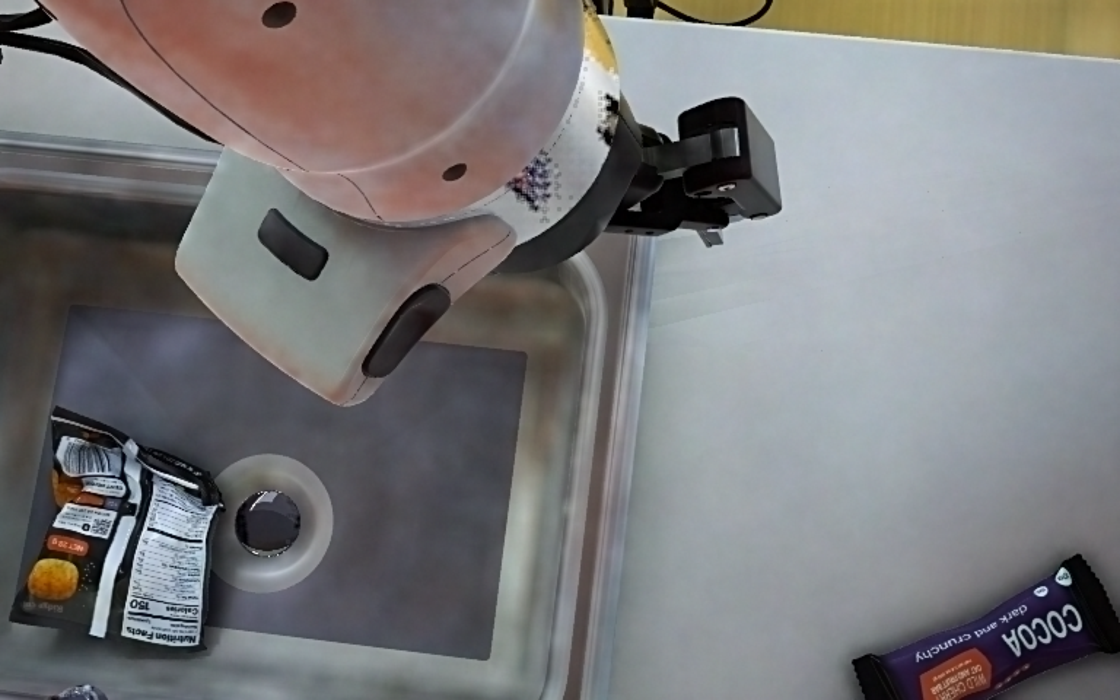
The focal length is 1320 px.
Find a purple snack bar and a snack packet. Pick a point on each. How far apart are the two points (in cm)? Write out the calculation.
Purple snack bar: pixel (971, 661), depth ≈ 71.2 cm
Snack packet: pixel (149, 506), depth ≈ 85.0 cm
Offset in the image plane ≈ 49.1 cm
Depth offset = 85.0 − 71.2 = 13.8 cm
Straight-line distance = √(offset in the image plane² + depth offset²) = √(49.1² + 13.8²) = 51.0 cm
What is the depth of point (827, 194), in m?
0.79
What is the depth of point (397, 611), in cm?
86.0
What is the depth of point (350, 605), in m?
0.86
